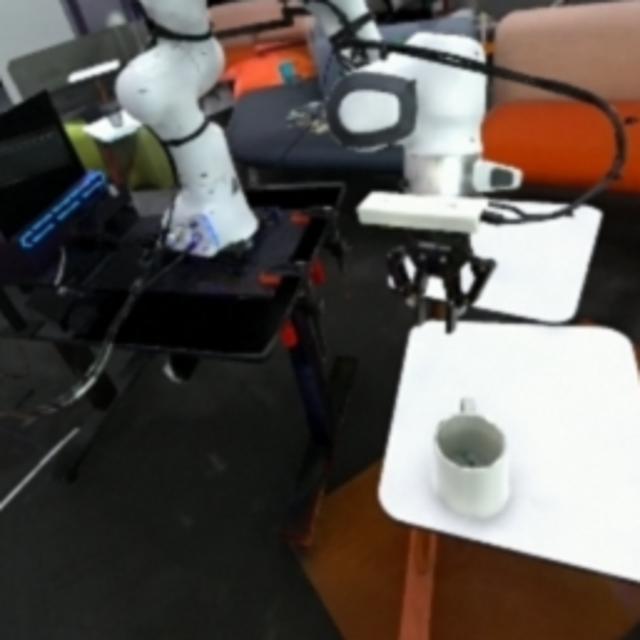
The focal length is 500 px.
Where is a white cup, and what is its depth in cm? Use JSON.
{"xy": [486, 501], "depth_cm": 64.2}
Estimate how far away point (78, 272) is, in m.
1.106
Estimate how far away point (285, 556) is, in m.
1.293
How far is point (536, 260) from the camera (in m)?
1.037
